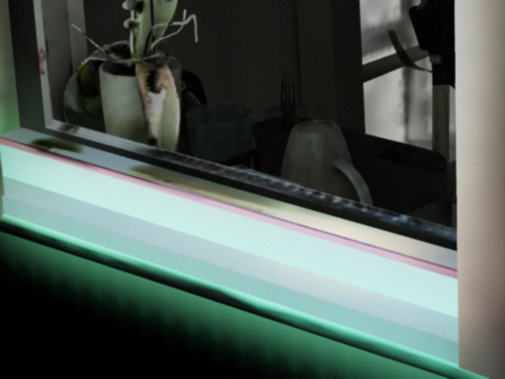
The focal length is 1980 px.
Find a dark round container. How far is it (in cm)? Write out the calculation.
Location: (200, 122)
Edge pixels: (187, 118), (253, 118)
Span in the image = 253 - 187 = 66 px
Physical span ~ 8.6 cm
Distance = focal length * physical span / span in the image = 1980 * 8.6 / 66 = 258.0 cm
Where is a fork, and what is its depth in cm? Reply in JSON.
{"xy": [289, 113], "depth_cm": 241.7}
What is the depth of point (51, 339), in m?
1.992
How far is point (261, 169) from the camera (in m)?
2.532
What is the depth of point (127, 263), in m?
1.819
